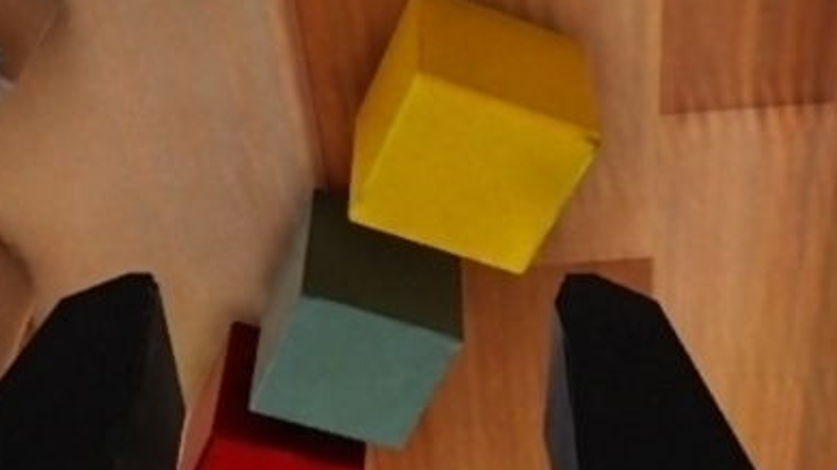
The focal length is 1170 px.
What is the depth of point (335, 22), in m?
0.190
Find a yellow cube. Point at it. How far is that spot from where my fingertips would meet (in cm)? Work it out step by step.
Where the fingertips would meet: at (362, 346), depth ≈ 14.1 cm
Yellow cube: at (454, 106), depth ≈ 16.5 cm
Ahead = object depth - fingertip depth = 16.5 - 14.1 = 2.4 cm
Right of the fingertips ≈ 1.1 cm
Down from the fingertips ≈ -3.0 cm
Total distance = √(ahead² + right² + down²) = √(2.4² + 1.1² + (-3.0)²) = 4.0 cm
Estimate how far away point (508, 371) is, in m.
0.238
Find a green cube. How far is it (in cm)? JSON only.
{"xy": [331, 369], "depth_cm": 19.6}
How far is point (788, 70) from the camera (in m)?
0.196
